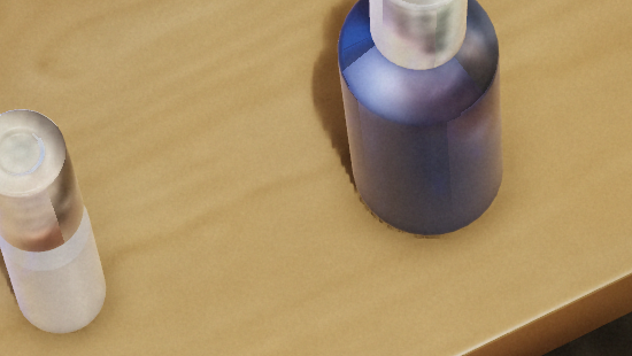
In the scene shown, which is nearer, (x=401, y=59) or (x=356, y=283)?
(x=401, y=59)

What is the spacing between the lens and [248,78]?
2.390ft

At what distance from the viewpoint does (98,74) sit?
0.731 m

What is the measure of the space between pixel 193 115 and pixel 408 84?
94 mm

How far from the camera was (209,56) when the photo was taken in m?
0.731

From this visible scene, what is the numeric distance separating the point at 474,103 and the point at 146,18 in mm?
116

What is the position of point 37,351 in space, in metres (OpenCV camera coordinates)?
(-0.065, 0.040, 0.705)

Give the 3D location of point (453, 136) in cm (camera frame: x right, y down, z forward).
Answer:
(3.0, -0.9, 65.8)

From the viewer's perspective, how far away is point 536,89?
2.375ft

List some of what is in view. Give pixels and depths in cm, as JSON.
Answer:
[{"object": "blue bottle", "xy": [432, 117], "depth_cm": 64.8}, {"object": "white bottle", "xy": [47, 289], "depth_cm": 67.6}]

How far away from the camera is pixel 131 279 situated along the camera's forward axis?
0.711m

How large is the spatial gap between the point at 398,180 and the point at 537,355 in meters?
0.071

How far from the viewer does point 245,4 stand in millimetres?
736

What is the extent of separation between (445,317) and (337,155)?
48 millimetres

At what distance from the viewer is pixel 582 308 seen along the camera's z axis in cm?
71.0

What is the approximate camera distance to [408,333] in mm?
702

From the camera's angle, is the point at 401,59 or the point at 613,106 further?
the point at 613,106
